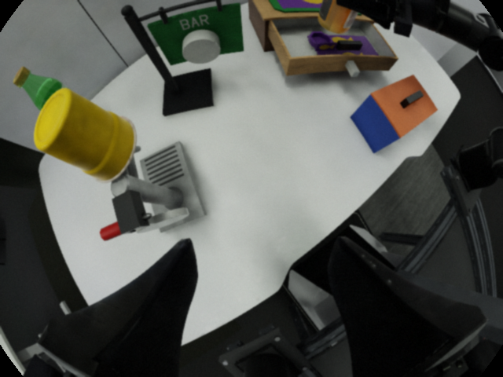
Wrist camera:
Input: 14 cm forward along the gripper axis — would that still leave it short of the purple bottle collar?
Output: yes
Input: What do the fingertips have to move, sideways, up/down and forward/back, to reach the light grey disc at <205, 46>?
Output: 6.9 cm left, 15.9 cm up and 21.5 cm forward
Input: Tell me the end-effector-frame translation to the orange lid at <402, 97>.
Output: 25.3 cm right, 11.1 cm up and 22.4 cm forward
